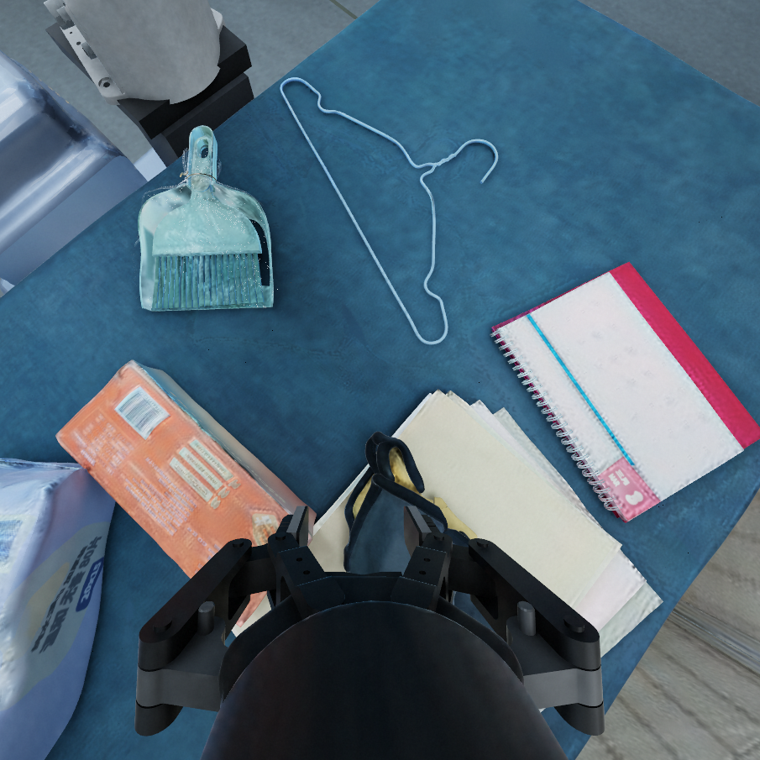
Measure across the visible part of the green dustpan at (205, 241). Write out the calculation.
Physical size ≈ 20.9 cm
Edge pixels: (203, 125), (207, 308)
Apparent size = √((207 - 203)² + (308 - 125)²) = 183 px
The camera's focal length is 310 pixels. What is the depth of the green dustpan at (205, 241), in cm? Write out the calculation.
Distance = focal length · physical size / apparent size = 310 · 20.9 / 183 = 35.4 cm
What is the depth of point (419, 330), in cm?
34.2
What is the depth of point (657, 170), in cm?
38.2
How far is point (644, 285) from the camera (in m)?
0.34
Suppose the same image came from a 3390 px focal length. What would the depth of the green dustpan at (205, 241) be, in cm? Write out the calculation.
Distance = focal length · physical size / apparent size = 3390 · 20.9 / 183 = 387.2 cm
